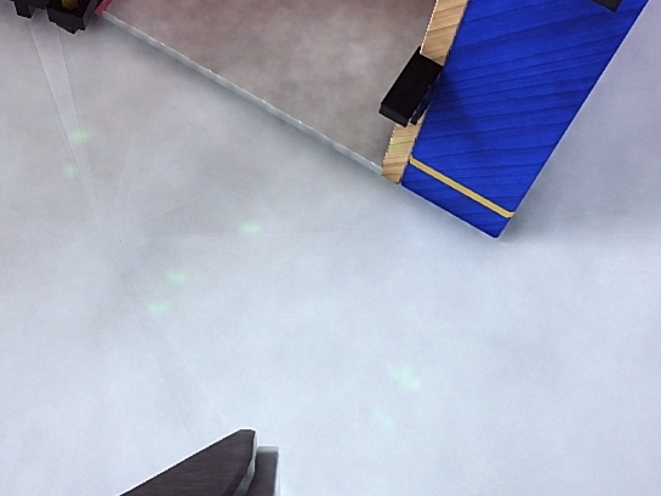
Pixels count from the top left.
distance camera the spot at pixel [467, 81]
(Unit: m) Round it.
About 0.23 metres.

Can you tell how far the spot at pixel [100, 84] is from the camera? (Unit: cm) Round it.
Roughly 29 centimetres.

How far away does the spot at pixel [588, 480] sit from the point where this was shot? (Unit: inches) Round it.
I'd say 10 inches.

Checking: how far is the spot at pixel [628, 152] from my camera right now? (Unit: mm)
Its depth is about 298 millimetres.

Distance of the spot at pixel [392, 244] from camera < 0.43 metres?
Yes.

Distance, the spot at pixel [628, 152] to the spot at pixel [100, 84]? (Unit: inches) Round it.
Roughly 6 inches in a straight line.

